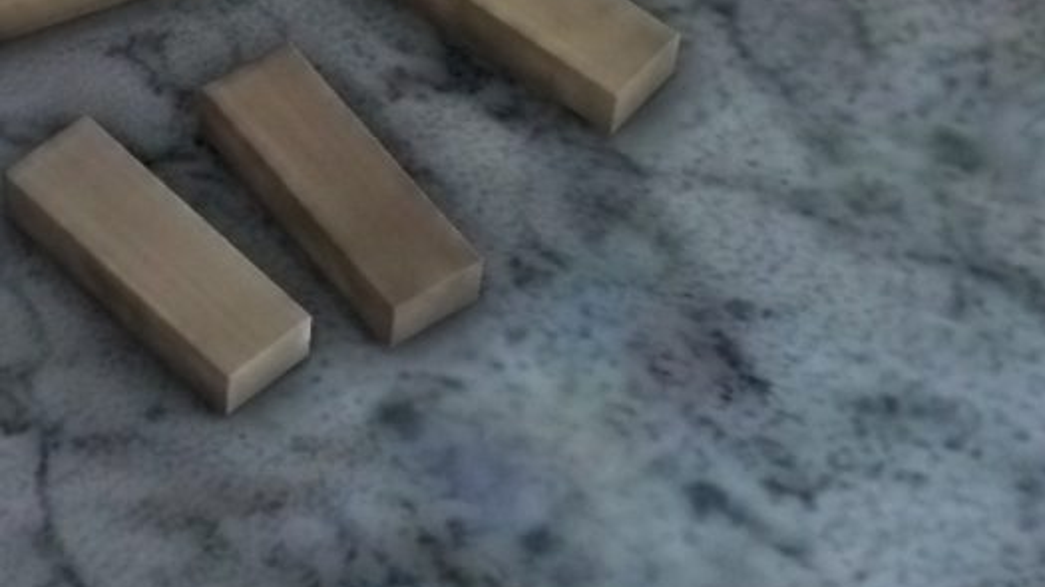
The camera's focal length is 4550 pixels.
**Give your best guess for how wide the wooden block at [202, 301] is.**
Approximately 29mm.

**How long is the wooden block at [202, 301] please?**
I'd guess 77mm.

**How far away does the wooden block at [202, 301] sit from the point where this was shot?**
Around 1002mm.

